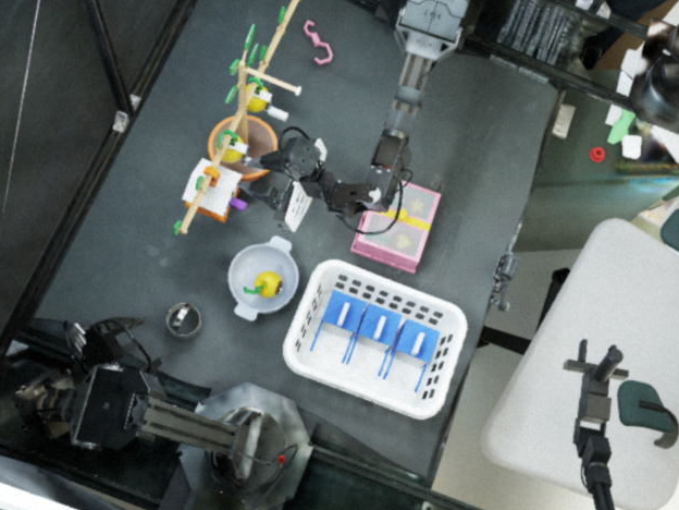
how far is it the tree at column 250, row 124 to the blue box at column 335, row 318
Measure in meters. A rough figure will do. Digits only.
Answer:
0.4
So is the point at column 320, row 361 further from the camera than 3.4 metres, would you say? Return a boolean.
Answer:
False
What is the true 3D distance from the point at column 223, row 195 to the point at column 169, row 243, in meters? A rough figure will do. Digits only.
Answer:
0.2
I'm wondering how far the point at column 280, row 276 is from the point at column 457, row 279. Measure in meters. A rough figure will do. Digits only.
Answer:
0.3
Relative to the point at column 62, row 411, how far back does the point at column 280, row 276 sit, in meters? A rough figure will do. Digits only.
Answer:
0.4
